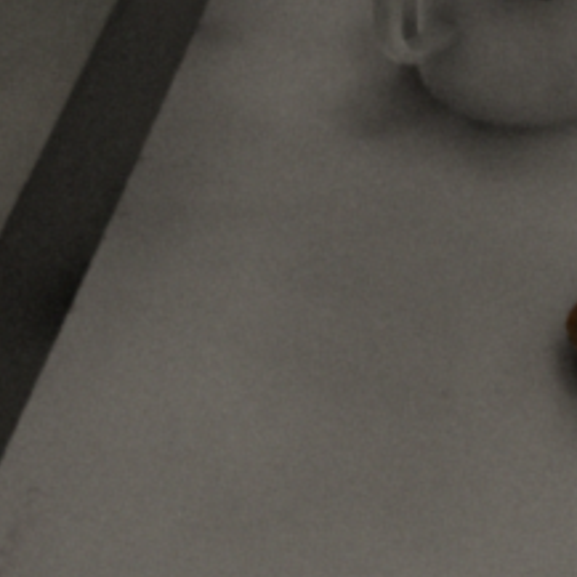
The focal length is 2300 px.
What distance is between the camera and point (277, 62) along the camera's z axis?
742mm

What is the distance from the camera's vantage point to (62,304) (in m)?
0.645

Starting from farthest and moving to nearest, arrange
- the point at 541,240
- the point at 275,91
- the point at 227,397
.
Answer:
the point at 275,91
the point at 541,240
the point at 227,397

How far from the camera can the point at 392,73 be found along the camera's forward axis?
73.6 cm

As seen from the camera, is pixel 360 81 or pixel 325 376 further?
pixel 360 81

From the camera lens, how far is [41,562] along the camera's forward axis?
1.908ft

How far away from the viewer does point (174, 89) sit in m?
0.732

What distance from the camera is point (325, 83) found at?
73.3cm

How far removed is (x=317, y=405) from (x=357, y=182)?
0.097 meters

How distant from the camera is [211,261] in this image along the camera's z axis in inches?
26.28

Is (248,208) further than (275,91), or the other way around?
(275,91)

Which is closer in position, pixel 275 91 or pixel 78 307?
pixel 78 307

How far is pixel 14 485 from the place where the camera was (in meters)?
0.602

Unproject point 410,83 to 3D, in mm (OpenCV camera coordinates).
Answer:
(39, -65, 732)

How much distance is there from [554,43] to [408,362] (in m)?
0.119

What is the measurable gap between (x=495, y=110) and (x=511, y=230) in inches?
1.96

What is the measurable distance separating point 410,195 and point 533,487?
124mm

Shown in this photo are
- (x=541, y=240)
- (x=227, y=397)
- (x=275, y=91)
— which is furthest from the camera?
(x=275, y=91)

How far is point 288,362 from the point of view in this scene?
2.082 ft

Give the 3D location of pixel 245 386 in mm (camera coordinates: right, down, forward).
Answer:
(-12, 27, 628)

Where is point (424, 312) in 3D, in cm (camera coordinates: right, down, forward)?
(3.8, 0.7, 64.9)

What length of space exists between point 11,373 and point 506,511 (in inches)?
5.26

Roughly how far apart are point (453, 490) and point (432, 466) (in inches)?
0.40
